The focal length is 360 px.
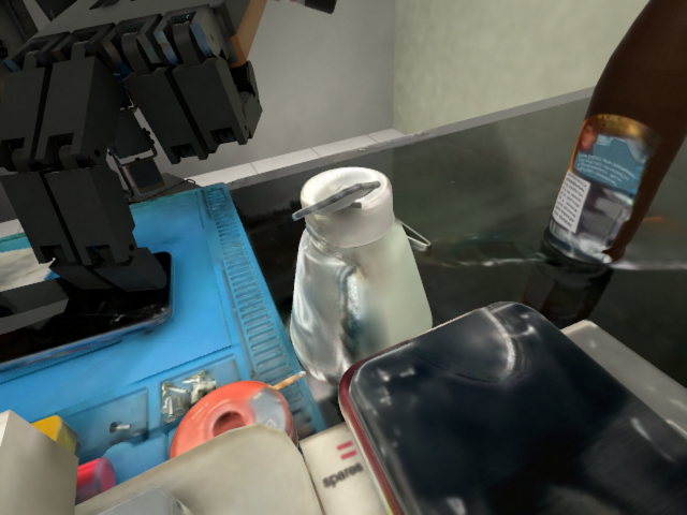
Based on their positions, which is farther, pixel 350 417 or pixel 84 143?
pixel 84 143

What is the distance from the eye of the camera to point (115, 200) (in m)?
0.192

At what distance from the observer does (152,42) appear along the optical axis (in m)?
0.188

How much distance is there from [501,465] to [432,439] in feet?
0.056

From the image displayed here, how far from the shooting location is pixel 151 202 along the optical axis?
339mm

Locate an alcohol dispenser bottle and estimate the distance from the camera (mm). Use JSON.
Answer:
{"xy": [368, 245], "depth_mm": 148}

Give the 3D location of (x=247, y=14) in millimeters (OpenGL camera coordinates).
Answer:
(-64, 162, -236)

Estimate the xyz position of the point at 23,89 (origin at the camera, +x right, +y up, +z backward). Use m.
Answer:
(-0.171, 0.090, -0.189)

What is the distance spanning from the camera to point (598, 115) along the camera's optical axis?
7.52 inches

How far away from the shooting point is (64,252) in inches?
7.90

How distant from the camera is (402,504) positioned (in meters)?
0.085

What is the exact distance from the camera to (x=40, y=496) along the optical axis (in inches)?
2.81

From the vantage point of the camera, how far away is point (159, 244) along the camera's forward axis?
287 millimetres

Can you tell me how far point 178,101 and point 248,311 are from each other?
5.14 inches

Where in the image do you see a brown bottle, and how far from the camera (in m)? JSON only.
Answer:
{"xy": [641, 108], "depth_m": 0.174}

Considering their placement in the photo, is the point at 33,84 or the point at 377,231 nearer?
the point at 377,231

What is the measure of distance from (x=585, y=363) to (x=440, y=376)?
1.75 inches

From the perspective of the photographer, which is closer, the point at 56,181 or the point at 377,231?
the point at 377,231

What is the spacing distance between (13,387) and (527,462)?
246 mm
